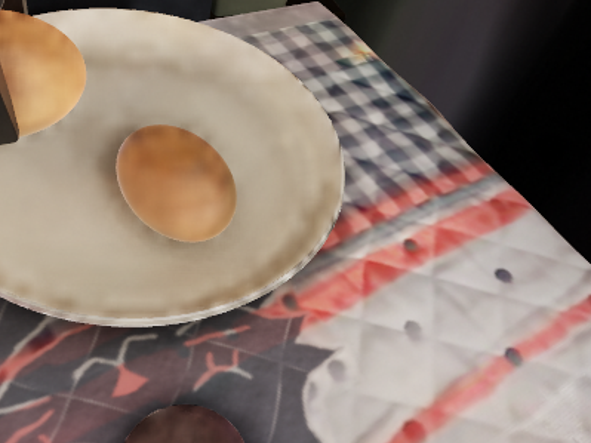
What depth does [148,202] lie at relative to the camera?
0.26 metres

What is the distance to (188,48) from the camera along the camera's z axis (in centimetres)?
35.7

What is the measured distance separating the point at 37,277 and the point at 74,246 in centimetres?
2.2

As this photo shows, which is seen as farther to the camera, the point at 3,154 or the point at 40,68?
the point at 3,154

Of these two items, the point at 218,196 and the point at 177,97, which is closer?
the point at 218,196

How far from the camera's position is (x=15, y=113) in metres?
0.21

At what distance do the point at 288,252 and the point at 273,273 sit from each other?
0.02m

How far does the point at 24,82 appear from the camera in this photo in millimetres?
204

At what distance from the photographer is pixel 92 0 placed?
469 mm

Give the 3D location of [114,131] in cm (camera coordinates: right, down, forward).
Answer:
(-9.0, -4.5, 31.8)

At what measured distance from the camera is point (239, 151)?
12.94 inches

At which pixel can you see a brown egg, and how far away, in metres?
[166, 180], 0.254 metres

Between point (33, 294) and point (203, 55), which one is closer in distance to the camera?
point (33, 294)

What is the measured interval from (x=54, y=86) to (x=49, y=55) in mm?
10

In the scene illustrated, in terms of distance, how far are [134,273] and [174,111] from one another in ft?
0.34

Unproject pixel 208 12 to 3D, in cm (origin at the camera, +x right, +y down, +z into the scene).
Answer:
(-6.9, -16.4, 50.4)

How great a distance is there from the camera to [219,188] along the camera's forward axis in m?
0.26

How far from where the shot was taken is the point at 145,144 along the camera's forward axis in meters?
0.26
